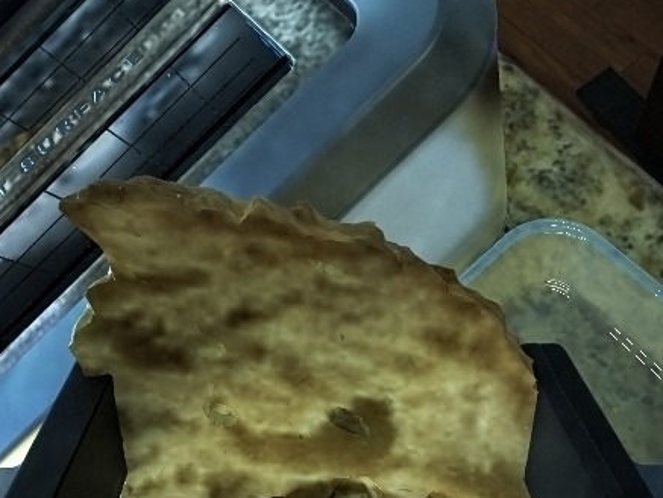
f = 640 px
[request] What's the camera's distance to pixel (299, 321), in centimetres? Roughly is fine. Write numbers in words.
[reply] ten centimetres
[request] Depth estimate for pixel (631, 49), please. In centimetres, please. Roughly is fine. Write numbers in words.
[reply] one hundred twenty-nine centimetres
[request] I need the actual distance from pixel (631, 49) to pixel (299, 321), not the on-screen one. In centimetres, please. Roughly is fine. Write numbers in words.
[reply] one hundred thirty-nine centimetres
[request] How far back from the lens is pixel (609, 120), in centimetres? Roughly is fine. Write numbers in words.
[reply] one hundred seventeen centimetres
